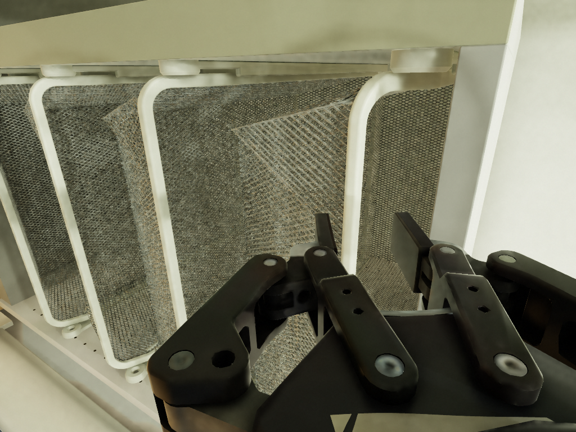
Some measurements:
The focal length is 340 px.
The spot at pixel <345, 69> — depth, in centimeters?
About 52 cm from the camera.
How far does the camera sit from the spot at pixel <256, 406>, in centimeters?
Close to 8 cm.
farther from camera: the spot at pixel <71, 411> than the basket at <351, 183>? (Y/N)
Y
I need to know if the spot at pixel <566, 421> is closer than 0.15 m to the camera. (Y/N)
Y
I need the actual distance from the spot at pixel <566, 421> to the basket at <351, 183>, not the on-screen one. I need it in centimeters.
Looks like 15 cm.
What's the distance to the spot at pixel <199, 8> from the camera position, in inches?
9 in.
